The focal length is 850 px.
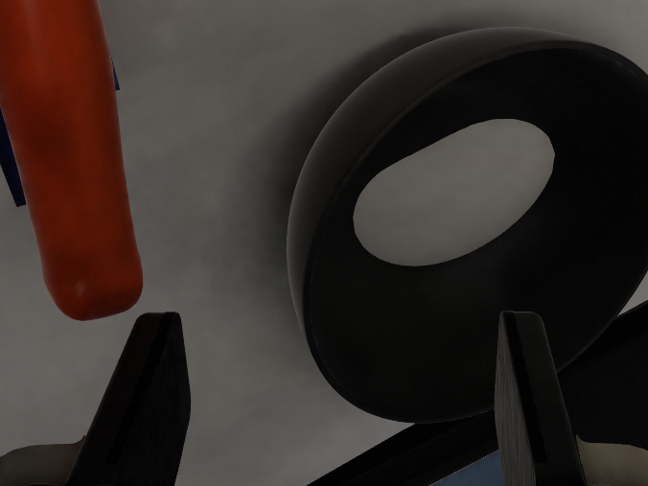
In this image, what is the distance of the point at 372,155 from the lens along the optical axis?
35.4 centimetres

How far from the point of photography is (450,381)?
38.0cm

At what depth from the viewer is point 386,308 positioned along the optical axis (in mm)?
389

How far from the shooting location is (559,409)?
112mm

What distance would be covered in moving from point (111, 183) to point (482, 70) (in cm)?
23.5

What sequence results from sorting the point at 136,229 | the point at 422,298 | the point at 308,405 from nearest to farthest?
the point at 136,229, the point at 422,298, the point at 308,405

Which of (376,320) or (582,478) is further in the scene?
(376,320)

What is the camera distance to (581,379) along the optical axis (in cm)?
64.6

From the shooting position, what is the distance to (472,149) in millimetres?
373

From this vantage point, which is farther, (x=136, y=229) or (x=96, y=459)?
(x=136, y=229)

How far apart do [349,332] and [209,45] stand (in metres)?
0.137

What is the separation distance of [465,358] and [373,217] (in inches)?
3.16

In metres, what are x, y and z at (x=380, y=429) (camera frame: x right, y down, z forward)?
(0.031, 0.102, 0.466)

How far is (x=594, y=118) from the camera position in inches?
14.23

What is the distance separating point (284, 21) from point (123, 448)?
0.224 m

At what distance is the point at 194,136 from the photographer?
0.318m

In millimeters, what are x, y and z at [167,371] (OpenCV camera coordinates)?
(-23, 19, 130)
